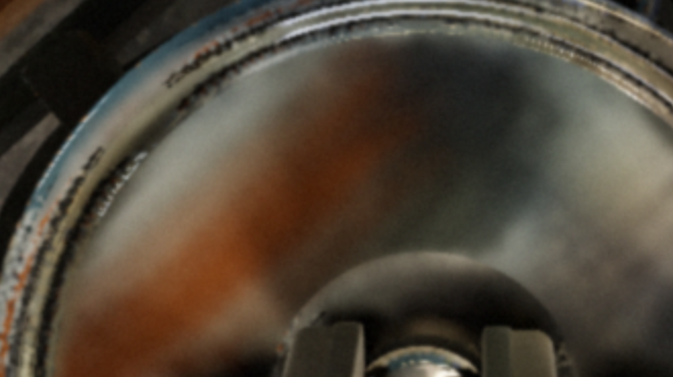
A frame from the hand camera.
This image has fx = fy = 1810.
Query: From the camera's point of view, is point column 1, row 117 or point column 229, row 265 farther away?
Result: point column 1, row 117
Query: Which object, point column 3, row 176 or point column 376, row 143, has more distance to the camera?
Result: point column 3, row 176
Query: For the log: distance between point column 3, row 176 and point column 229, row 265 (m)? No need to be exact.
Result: 0.08 metres
